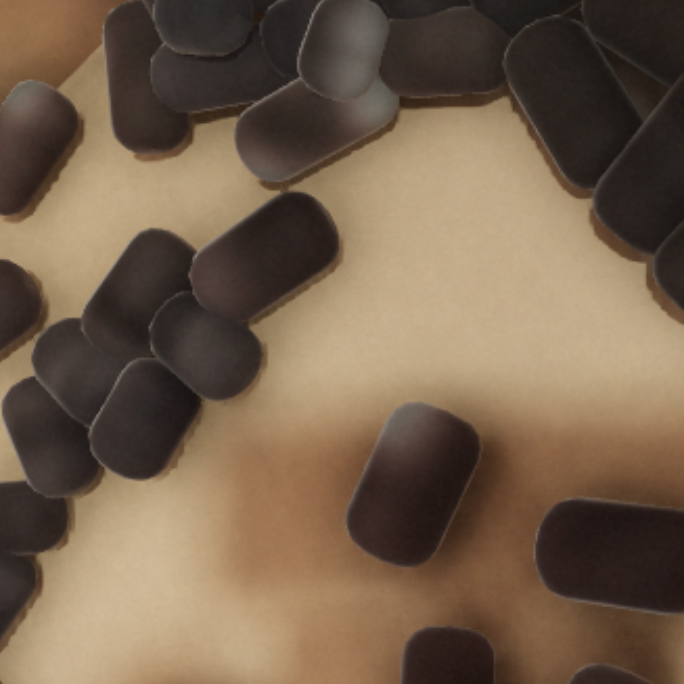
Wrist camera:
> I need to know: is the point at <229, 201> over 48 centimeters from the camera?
no
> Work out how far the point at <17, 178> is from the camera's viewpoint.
27.9 centimeters
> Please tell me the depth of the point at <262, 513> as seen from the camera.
25.6 centimeters
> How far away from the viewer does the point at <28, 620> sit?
27.7 centimeters
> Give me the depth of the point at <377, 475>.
22.8 centimeters
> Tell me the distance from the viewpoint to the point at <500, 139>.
24.4 centimeters
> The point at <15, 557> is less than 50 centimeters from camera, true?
yes
